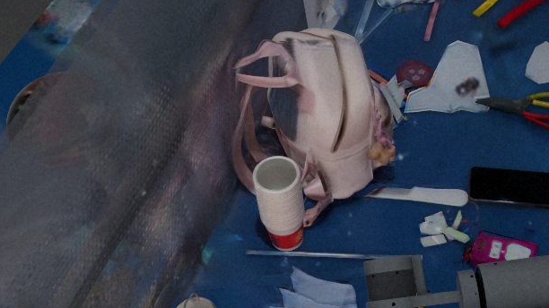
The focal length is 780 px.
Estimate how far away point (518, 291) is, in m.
0.92
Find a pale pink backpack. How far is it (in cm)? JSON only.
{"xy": [328, 104], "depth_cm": 121.4}
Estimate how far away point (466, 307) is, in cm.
92.7
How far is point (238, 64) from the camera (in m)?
1.25
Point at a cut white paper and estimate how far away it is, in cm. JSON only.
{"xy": [465, 77], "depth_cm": 152.3}
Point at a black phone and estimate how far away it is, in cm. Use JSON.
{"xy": [534, 189], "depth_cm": 133.4}
